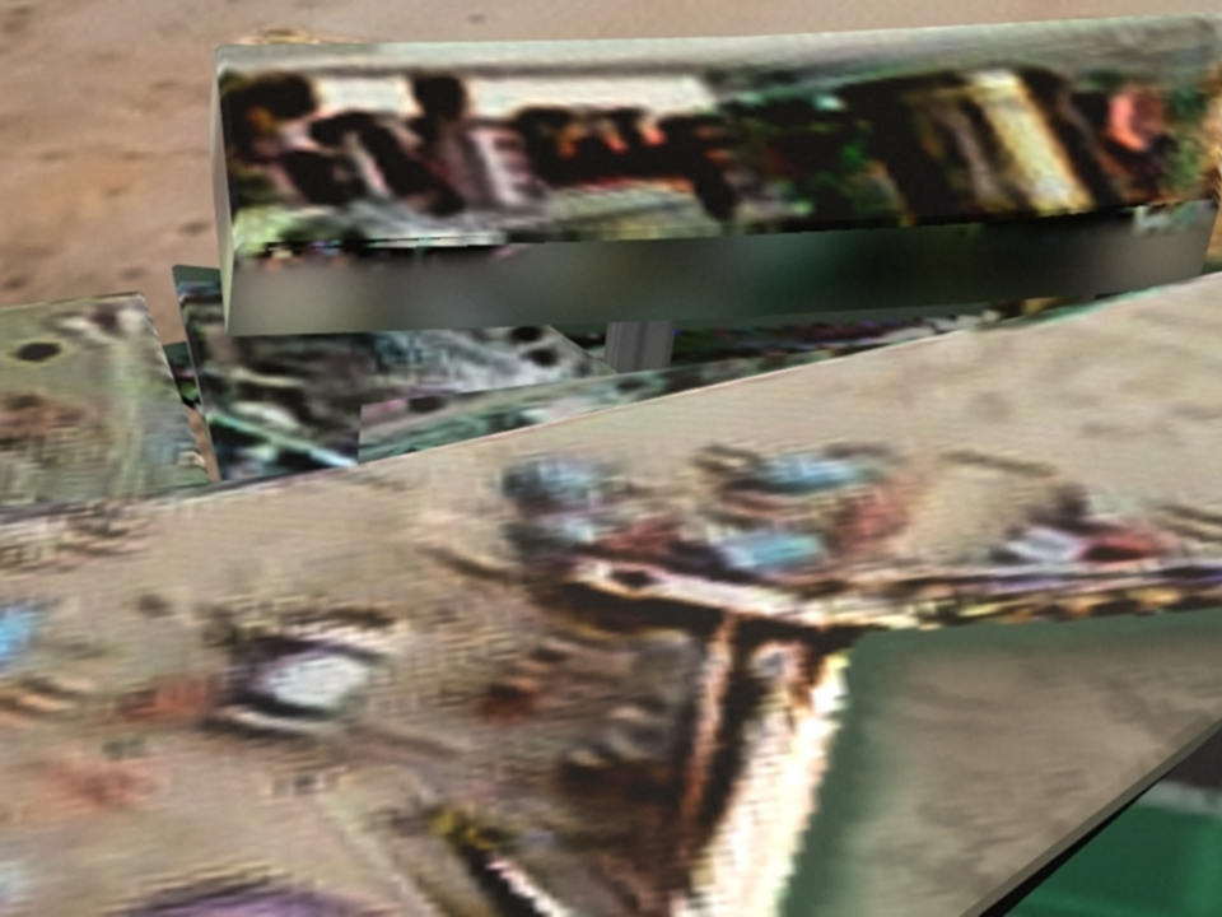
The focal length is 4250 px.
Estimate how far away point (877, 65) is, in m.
0.556
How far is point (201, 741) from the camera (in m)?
0.376
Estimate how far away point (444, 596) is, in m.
0.399
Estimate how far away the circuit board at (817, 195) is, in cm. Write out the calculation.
Physical span ≈ 12.9 cm
Edges: (215, 216), (1221, 182)
Span in pixels = sqrt((1221 - 215)^2 + (216 - 182)^2) = 1007 px
Depth = focal length * physical span / span in pixels = 4250 * 12.9 / 1007 = 54.4 cm
